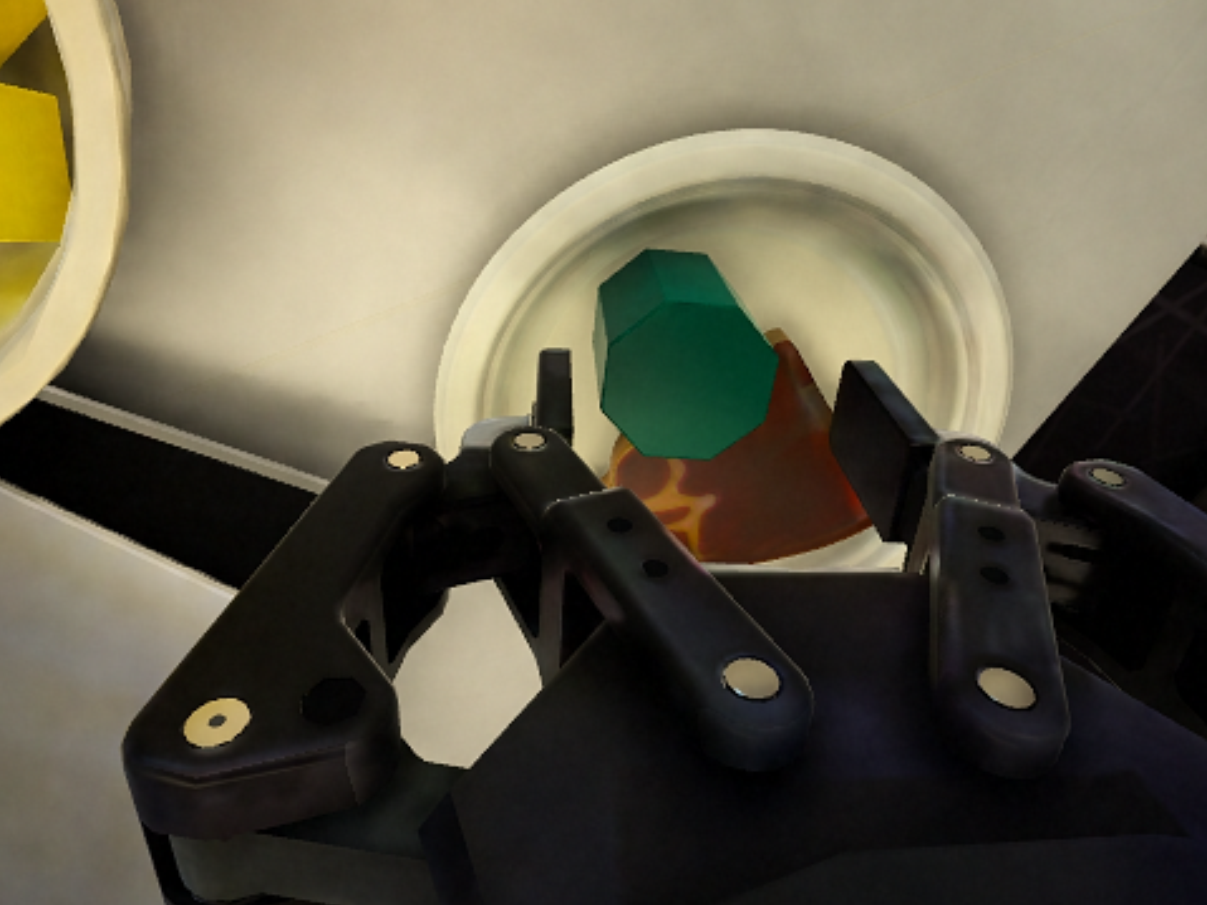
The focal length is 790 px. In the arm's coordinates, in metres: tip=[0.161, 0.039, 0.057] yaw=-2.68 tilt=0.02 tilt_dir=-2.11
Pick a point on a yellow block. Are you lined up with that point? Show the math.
Yellow block: at (21, 185)
Spot straight below the gripper: (676, 324)
Gap right in the picture: about -0.137 m
Gap up in the picture: about 0.036 m
Picture right, in the arm's axes = (cos(yaw), sin(yaw)) = (cos(-2.68), sin(-2.68)) = (-0.895, -0.445)
Picture up, in the arm's axes = (-sin(yaw), cos(yaw)) = (0.445, -0.895)
Move = gap right * picture right + gap up * picture up = -0.137 * (-0.895, -0.445) + 0.036 * (0.445, -0.895) = (0.139, 0.029) m
Goal = tip + move = (0.161, 0.039) + (0.139, 0.029) = (0.300, 0.068) m
Length of the move = sqrt(0.139^2 + 0.029^2) = 0.142 m
Lined up (within 0.02 m)? 0.142 >= 0.02, so no
